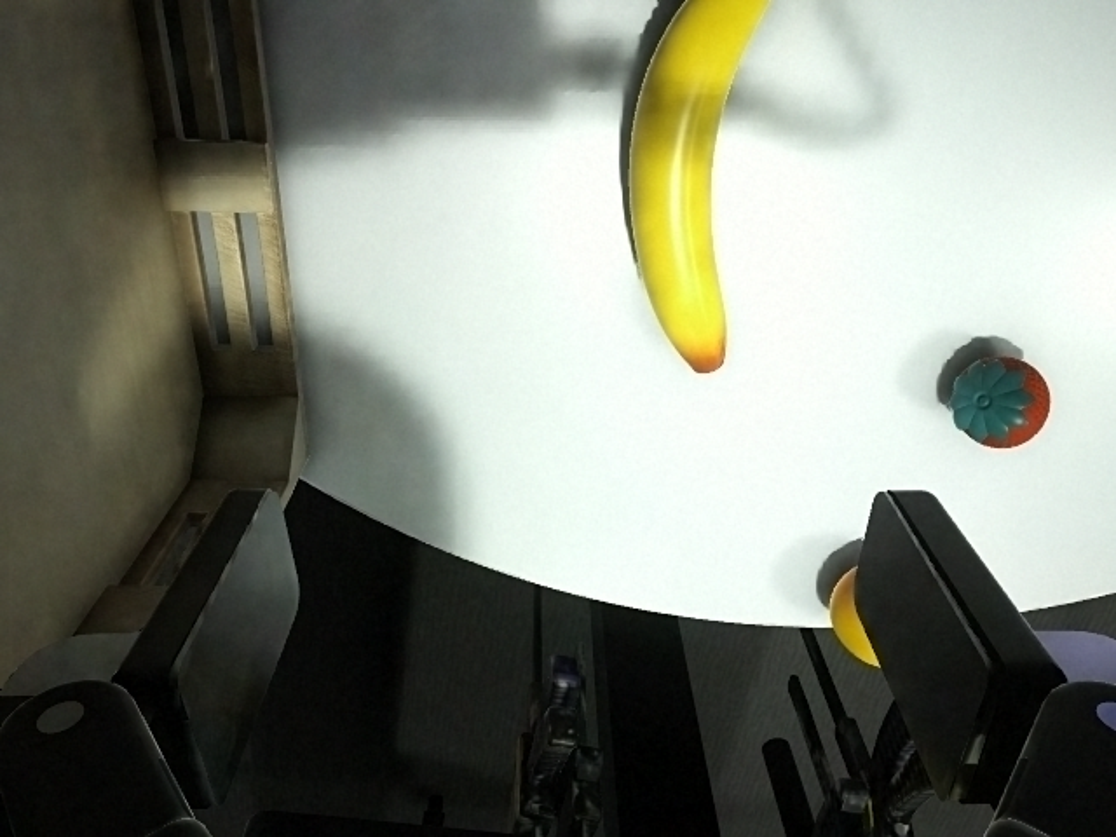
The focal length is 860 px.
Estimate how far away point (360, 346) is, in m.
0.429
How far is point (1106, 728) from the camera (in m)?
0.078
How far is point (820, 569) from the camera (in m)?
0.498
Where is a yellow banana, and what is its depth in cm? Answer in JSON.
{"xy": [661, 203], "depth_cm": 36.0}
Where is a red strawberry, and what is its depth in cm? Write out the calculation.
Position in the image: (979, 407)
Edges: (988, 446), (1012, 357)
Span in the image = √((1012 − 988)² + (446 − 357)²) = 92 px
Actual span ≈ 4.4 cm
Depth = focal length × actual span ÷ span in the image = 860 × 4.4 ÷ 92 = 41.1 cm
